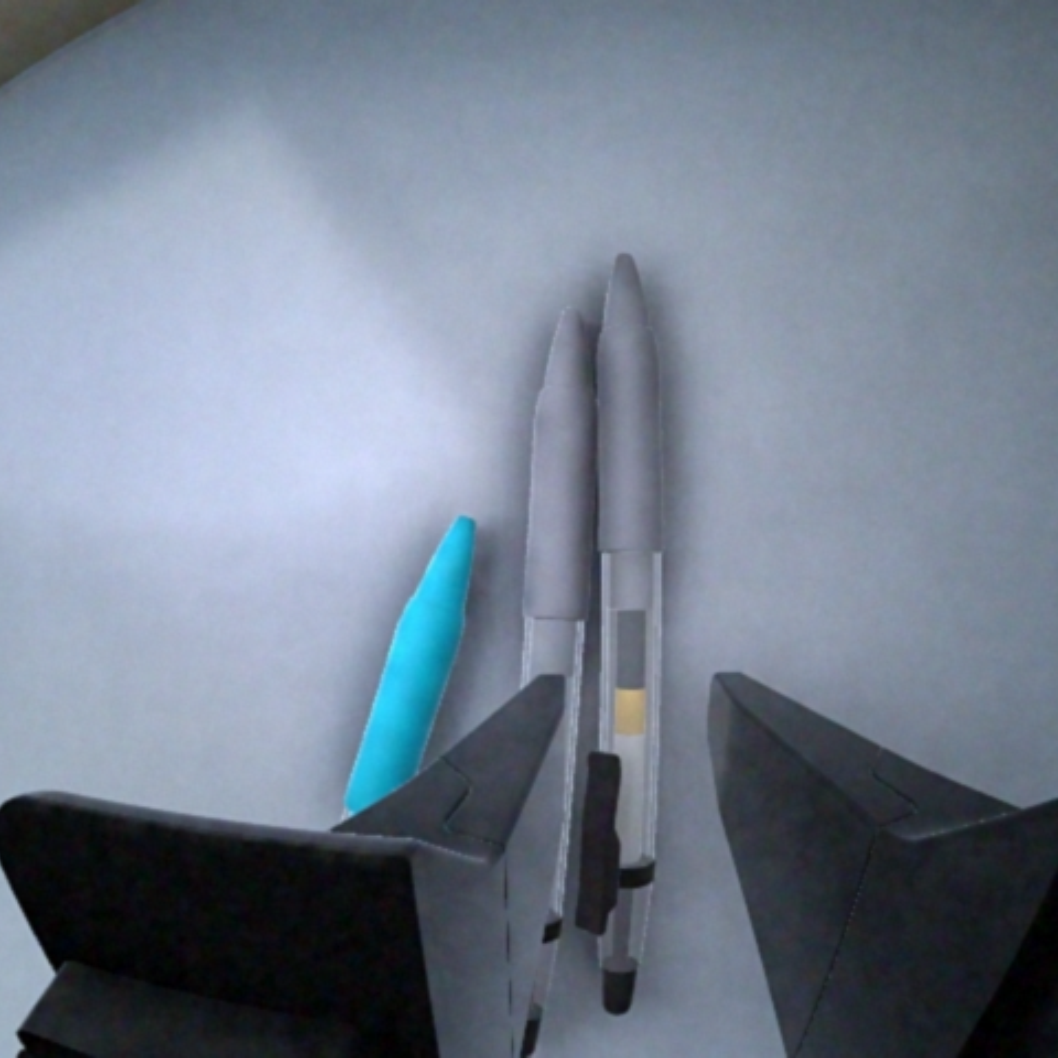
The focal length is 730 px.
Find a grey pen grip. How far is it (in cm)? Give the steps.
Location: (624, 486)
Edge pixels: (597, 404), (661, 403)
Span in pixels = √((661 - 597)² + (404 - 403)²) = 64 px
Actual span ≈ 1.1 cm
Depth = focal length · actual span / span in pixels = 730 · 1.1 / 64 = 12.5 cm
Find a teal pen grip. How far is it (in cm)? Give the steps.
Location: (411, 673)
Edge pixels: (388, 657), (449, 677)
Span in pixels = √((449 - 388)² + (677 - 657)²) = 64 px
Actual span ≈ 1.1 cm
Depth = focal length · actual span / span in pixels = 730 · 1.1 / 64 = 12.5 cm
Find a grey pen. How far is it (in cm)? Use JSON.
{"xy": [629, 611], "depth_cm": 12.1}
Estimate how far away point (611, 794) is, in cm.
11.6
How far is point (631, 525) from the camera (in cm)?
12.2
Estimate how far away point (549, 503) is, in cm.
12.4
